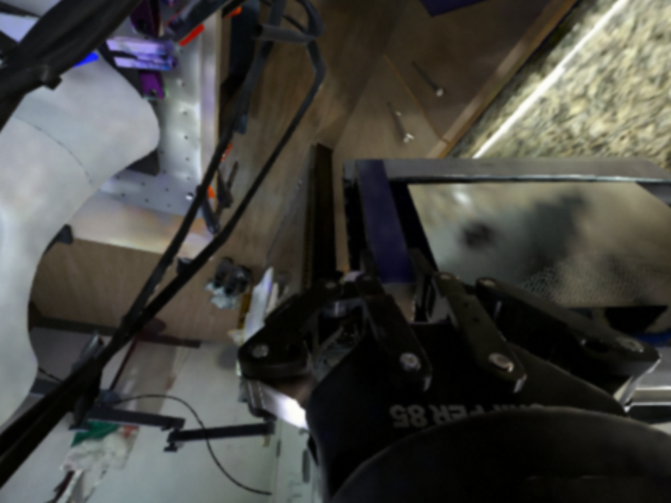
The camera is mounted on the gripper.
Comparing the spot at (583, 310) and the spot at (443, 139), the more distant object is the spot at (443, 139).
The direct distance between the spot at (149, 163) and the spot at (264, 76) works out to 799 millimeters.
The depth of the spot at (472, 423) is 38 millimeters.
